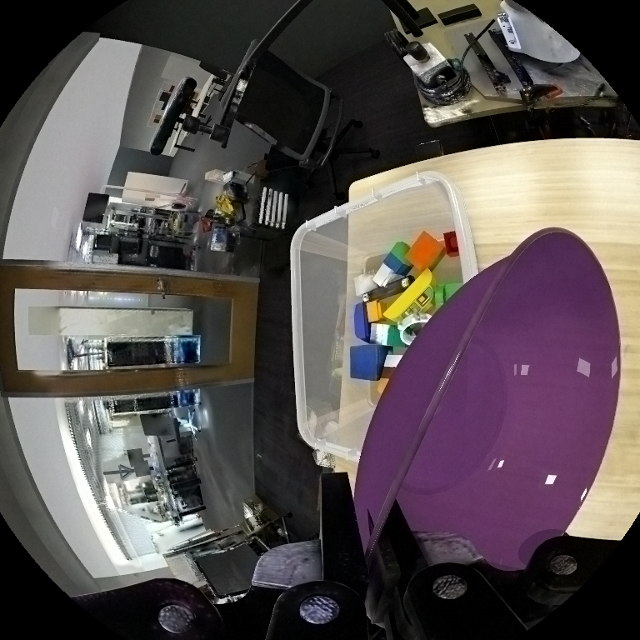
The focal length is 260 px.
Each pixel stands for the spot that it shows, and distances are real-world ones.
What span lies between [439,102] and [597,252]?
0.440 meters

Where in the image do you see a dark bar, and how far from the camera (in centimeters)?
(403, 285), 35.7 centimeters

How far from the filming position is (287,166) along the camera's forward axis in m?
1.355

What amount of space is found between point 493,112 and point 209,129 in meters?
0.572

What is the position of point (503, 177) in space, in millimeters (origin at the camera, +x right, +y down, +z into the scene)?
(268, -208, 267)

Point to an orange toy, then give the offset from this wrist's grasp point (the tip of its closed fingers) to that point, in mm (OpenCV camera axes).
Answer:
(423, 247), offset (134, -152, 264)

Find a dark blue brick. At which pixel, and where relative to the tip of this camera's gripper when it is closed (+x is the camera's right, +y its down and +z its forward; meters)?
[363, 330], offset (0.060, -0.035, 0.342)

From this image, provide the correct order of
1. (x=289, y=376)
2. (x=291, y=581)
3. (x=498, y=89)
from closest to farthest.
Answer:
(x=291, y=581), (x=498, y=89), (x=289, y=376)

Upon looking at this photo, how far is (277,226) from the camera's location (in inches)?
72.60

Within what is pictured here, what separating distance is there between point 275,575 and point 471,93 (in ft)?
2.198

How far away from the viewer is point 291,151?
111.1 centimetres

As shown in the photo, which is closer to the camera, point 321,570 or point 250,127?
point 321,570

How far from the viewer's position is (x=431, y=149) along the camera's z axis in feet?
1.234

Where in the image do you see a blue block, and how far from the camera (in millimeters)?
[370, 364], 377 millimeters

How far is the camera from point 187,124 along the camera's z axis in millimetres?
350

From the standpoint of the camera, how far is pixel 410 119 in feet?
3.972

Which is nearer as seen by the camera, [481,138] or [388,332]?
[388,332]

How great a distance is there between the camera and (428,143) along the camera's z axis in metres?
0.378

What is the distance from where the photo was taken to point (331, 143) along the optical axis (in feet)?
3.936

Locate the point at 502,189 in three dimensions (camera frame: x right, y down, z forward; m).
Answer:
(0.263, -0.188, 0.271)
